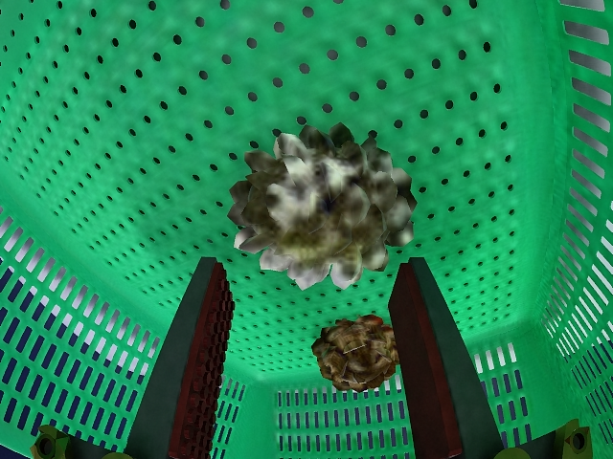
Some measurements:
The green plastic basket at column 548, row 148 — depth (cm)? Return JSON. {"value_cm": 6.8}
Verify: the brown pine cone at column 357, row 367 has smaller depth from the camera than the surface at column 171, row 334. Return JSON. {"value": false}
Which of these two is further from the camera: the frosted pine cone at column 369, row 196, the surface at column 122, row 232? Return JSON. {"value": "surface at column 122, row 232"}
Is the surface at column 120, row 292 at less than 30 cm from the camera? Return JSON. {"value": true}
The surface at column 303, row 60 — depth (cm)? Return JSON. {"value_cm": 6.1}
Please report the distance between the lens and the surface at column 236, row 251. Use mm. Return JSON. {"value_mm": 107}
